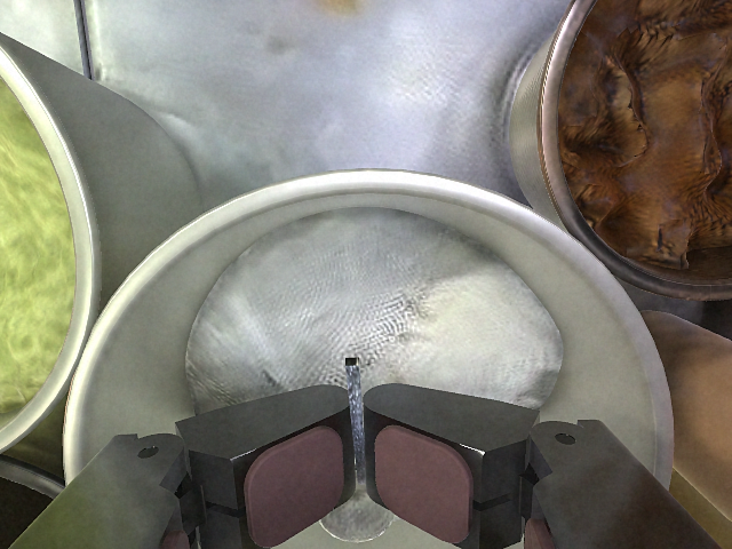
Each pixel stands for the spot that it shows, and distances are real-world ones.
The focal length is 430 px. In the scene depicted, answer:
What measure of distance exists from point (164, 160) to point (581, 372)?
0.195 m

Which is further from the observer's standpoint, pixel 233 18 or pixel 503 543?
pixel 233 18

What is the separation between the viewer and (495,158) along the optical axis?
221 mm

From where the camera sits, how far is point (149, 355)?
16.5 centimetres

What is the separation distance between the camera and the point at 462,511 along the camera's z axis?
117 millimetres

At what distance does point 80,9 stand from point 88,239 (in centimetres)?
15.4

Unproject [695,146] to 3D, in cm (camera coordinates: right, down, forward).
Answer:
(12.8, -4.9, 16.9)

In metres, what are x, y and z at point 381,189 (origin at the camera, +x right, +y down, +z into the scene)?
(0.004, -0.024, 0.122)

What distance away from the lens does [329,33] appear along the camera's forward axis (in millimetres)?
208

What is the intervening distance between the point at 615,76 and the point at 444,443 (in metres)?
0.153

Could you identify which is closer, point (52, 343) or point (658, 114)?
point (52, 343)

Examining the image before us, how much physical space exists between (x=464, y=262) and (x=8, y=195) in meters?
0.180

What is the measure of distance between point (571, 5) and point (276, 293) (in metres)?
0.157

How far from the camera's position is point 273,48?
0.209 m

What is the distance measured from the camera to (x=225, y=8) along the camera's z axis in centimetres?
20.5

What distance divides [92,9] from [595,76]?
22.6 centimetres

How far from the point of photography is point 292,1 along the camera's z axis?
20.5 cm

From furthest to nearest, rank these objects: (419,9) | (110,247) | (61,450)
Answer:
1. (419,9)
2. (61,450)
3. (110,247)

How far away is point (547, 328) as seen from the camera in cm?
18.2

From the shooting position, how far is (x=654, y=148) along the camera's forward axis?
178 millimetres

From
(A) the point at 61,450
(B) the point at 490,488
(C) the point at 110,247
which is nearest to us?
(B) the point at 490,488

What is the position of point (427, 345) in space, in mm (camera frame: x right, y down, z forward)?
(29, 34, 209)

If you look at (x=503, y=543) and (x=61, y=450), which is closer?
(x=503, y=543)
